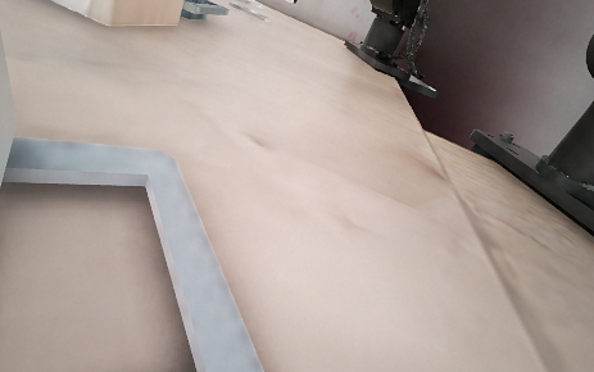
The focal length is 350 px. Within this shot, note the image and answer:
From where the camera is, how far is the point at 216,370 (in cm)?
5.3

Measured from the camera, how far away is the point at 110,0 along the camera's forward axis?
7.79 inches

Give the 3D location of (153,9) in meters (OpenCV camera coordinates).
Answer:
(-0.098, -0.121, 0.237)

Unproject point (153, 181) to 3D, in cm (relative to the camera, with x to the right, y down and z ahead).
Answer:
(-3.5, -0.1, 8.5)

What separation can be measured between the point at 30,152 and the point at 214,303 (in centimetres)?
5.4

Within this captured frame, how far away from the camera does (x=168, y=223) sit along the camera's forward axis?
7.4 centimetres

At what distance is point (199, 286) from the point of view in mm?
64

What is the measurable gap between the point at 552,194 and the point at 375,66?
0.38m

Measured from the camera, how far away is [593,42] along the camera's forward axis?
247 mm

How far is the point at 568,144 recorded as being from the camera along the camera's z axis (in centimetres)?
24.8

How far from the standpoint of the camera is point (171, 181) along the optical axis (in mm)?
87

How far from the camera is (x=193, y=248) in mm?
71

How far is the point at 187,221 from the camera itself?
7.8cm

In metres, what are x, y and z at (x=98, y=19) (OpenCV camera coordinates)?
(-0.116, -0.097, 0.203)
